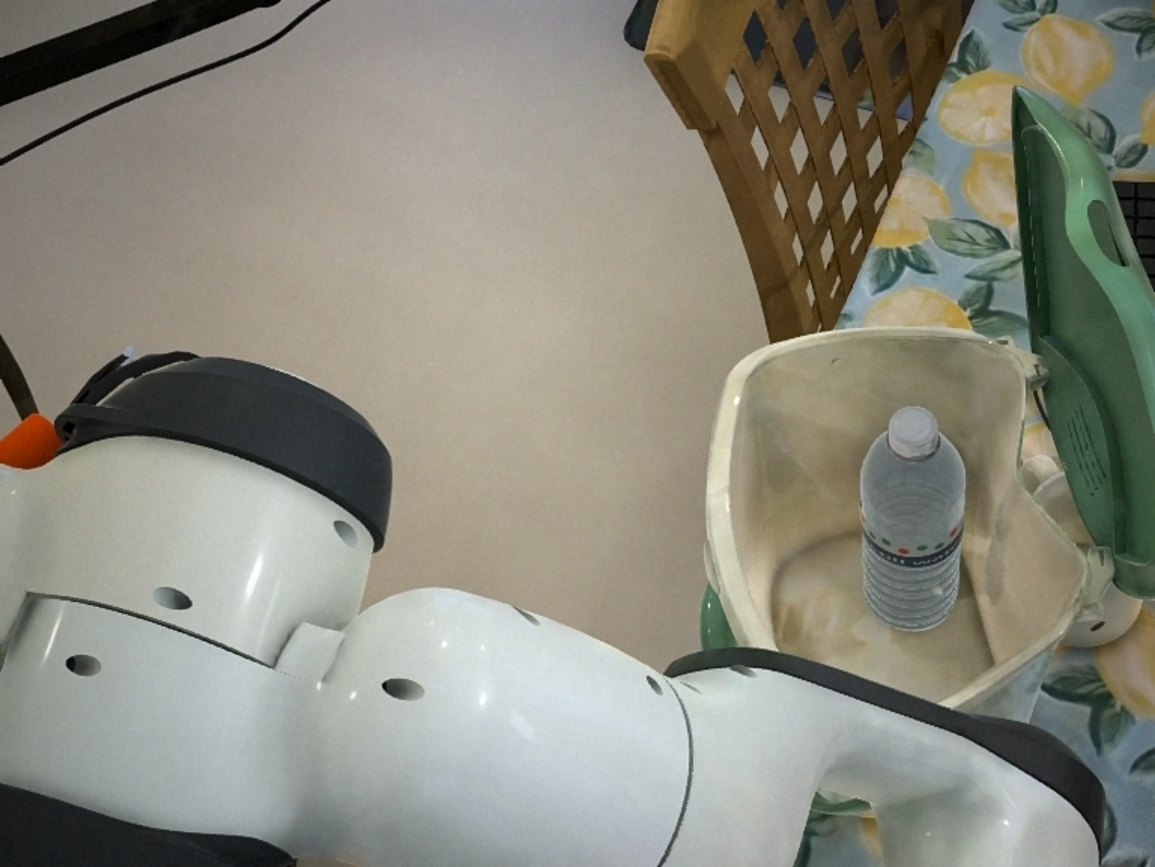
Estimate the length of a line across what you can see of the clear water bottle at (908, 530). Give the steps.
Real span ≈ 6.3 cm
Edges: (862, 530), (964, 530)
Span in the image = 964 − 862 = 102 px
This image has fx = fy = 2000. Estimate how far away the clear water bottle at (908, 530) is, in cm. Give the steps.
Depth = focal length × real span / span in the image = 2000 × 6.3 / 102 = 123.5 cm
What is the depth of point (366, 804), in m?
0.634
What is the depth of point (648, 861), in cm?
66.6
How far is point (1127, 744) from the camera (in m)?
1.294
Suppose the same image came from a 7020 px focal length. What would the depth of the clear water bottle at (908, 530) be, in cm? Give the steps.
Depth = focal length × real span / span in the image = 7020 × 6.3 / 102 = 433.6 cm
